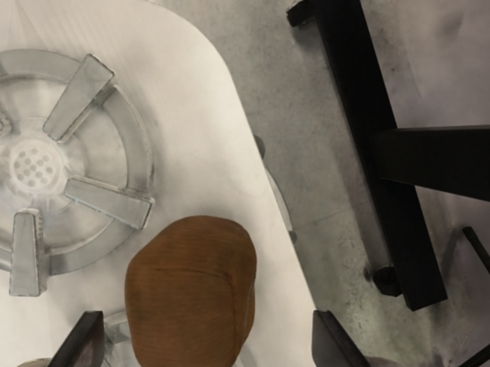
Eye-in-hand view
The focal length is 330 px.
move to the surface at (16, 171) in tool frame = Left 0.108 m, up 0.060 m, forward 0.047 m.
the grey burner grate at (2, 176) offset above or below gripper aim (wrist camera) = Up 0.057 m.
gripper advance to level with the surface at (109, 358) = 0.039 m.
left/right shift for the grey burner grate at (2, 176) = Left 0.116 m.
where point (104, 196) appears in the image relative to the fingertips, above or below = Above.
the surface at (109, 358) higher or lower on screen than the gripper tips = Lower.
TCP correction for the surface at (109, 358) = Left 0.057 m, down 0.051 m.
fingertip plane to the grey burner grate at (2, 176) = 0.048 m.
